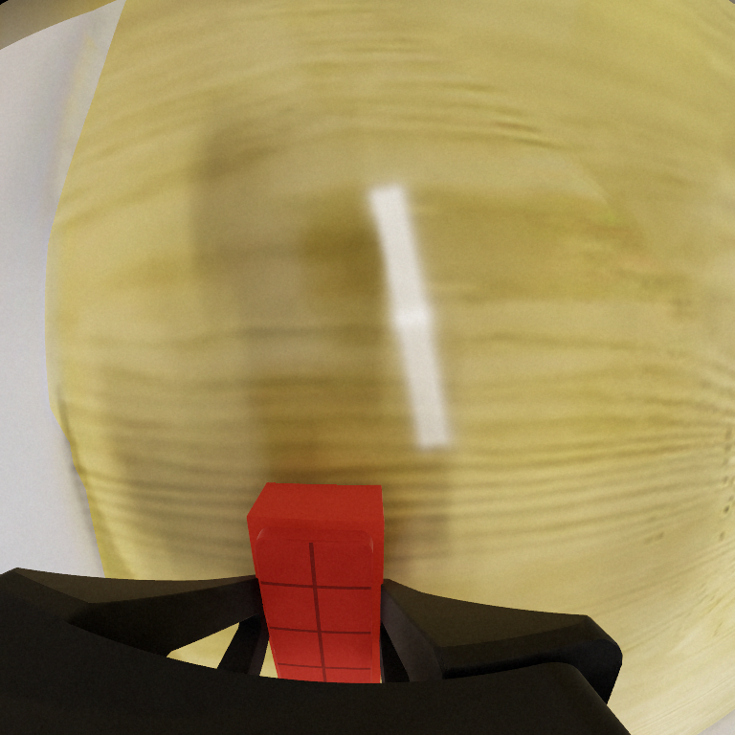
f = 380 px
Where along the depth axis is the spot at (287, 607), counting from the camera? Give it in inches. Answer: 3.1 inches
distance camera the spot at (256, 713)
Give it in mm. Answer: 20 millimeters
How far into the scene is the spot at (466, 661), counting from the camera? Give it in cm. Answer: 2.6 centimeters
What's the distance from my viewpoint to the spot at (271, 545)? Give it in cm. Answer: 7.6 centimeters
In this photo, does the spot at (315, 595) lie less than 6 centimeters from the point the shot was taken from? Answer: no
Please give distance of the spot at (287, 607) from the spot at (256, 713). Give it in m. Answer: 0.067 meters
